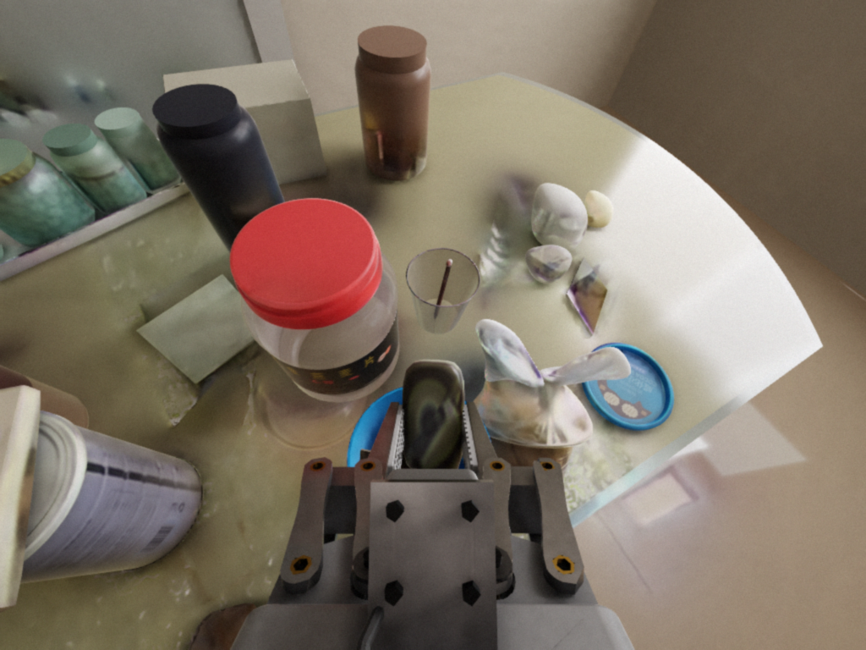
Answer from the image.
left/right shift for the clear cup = right: 2.6 cm
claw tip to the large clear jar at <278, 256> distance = 17.9 cm
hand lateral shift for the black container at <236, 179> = left: 20.1 cm
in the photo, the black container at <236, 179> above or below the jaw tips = above
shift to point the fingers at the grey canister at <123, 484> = left: 23.0 cm, then down: 7.7 cm
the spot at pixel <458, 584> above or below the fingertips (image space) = below
